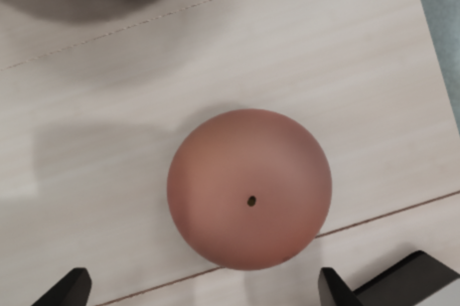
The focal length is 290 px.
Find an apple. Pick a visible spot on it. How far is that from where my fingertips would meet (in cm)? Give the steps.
Where the fingertips would meet: pixel (204, 275), depth ≈ 10.8 cm
Apple: pixel (261, 185), depth ≈ 10.3 cm
Forward = object depth - fingertip depth = 10.3 - 10.8 = -0.5 cm
Right of the fingertips ≈ 2.1 cm
Down from the fingertips ≈ -3.5 cm
Straight-line distance = sqrt(forward^2 + right^2 + down^2) = sqrt((-0.5)^2 + 2.1^2 + (-3.5)^2) = 4.1 cm
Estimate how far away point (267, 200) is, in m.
0.104
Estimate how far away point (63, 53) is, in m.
0.163
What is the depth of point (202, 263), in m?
0.170
